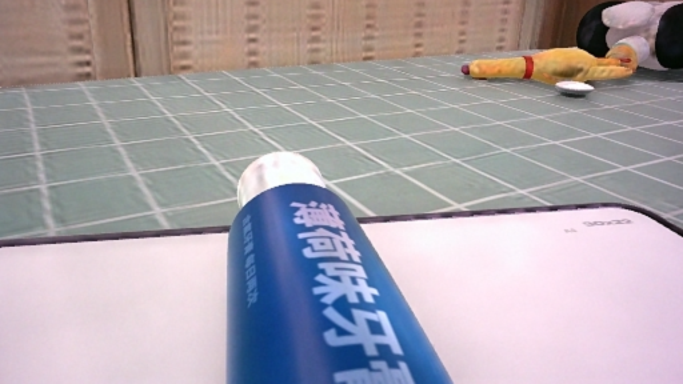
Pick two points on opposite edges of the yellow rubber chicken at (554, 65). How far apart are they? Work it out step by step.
True span ≈ 14.8 cm
Edge pixels: (467, 74), (630, 59)
Span in the image = √((630 - 467)² + (74 - 59)²) = 164 px
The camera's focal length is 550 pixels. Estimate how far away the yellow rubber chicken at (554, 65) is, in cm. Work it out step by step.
Depth = focal length × true span / span in the image = 550 × 14.8 / 164 = 49.6 cm
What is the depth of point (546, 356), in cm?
13.7
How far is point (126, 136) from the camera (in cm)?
30.6
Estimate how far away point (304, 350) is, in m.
0.09
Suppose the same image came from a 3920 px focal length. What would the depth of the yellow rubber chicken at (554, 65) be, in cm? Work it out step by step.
Depth = focal length × true span / span in the image = 3920 × 14.8 / 164 = 353.8 cm
